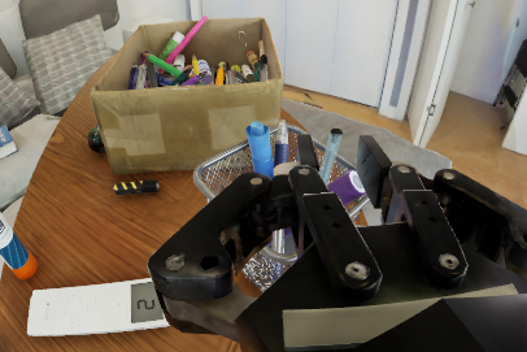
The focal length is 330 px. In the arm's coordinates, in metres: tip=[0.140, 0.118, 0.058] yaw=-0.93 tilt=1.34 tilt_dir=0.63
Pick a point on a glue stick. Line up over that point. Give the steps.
Glue stick: pixel (25, 263)
Where the gripper would land: (307, 283)
Error right in the picture: about -0.260 m
Error up in the picture: about -0.006 m, after correcting for the viewing angle (in raw pixels, the point is above the landing spot)
Picture right, in the arm's axes = (cos(yaw), sin(yaw)) = (cos(-0.93), sin(-0.93)) = (0.598, -0.802)
Picture up, in the arm's axes = (-sin(yaw), cos(yaw)) = (0.802, 0.598)
Move = error right * picture right + error up * picture up = -0.260 * (0.598, -0.802) + (-0.006) * (0.802, 0.598) = (-0.160, 0.205) m
New position = tip + move = (0.140, 0.118) + (-0.160, 0.205) = (-0.020, 0.323) m
Distance to move = sqrt((-0.160)^2 + 0.205^2) = 0.260 m
Lined up before moving (within 0.02 m)? 0.260 >= 0.02, so no
